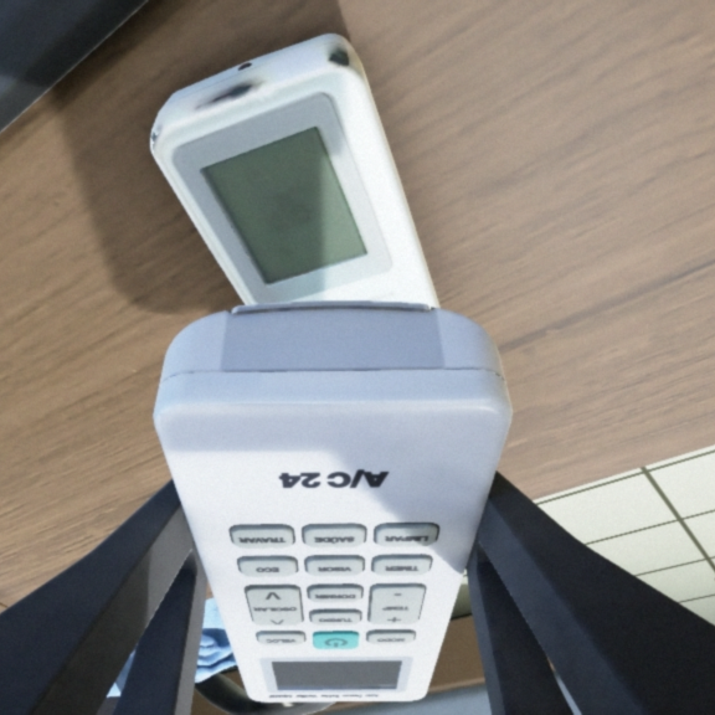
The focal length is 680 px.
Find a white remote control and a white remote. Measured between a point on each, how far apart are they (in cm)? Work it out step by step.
White remote control: pixel (358, 428), depth: about 8.3 cm
White remote: pixel (277, 123), depth: about 12.9 cm
Difference in the image plane: about 5.5 cm
Depth difference = 12.9 - 8.3 = 4.6 cm
Distance = sqrt(difference in the image plane^2 + depth difference^2) = sqrt(5.5^2 + 4.6^2) = 7.2 cm
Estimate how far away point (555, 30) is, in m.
0.14
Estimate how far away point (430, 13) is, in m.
0.13
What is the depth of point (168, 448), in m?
0.09
